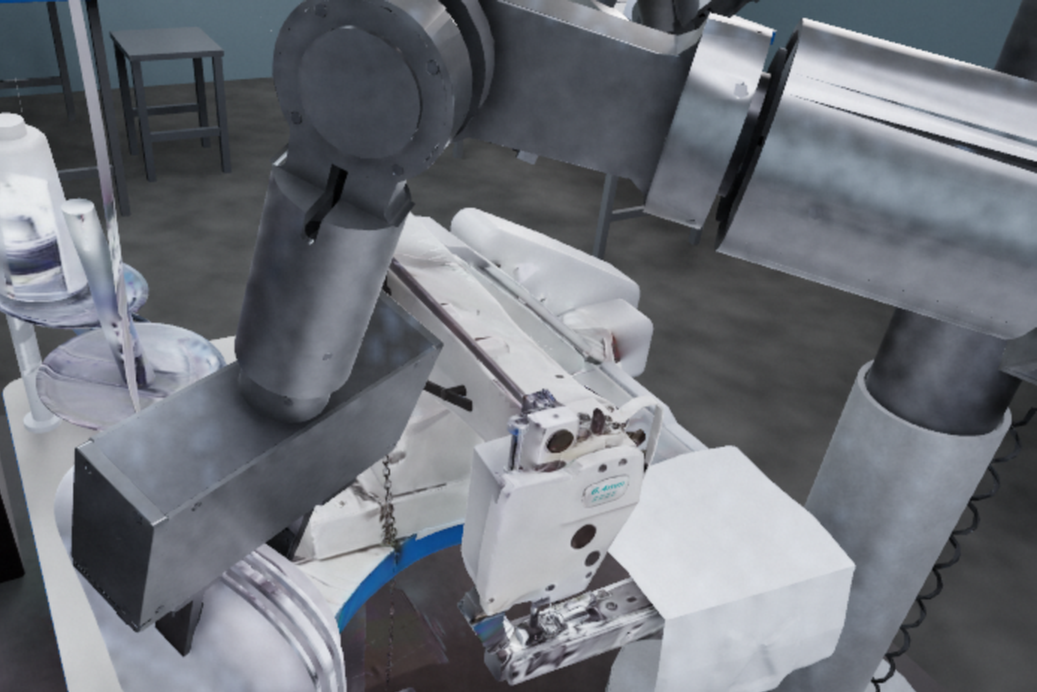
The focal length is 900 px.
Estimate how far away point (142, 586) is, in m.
0.343
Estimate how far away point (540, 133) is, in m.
0.293
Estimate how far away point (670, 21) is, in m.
1.070
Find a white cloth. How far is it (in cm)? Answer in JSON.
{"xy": [725, 616], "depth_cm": 81.7}
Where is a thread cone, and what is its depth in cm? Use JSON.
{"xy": [14, 157], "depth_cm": 61.7}
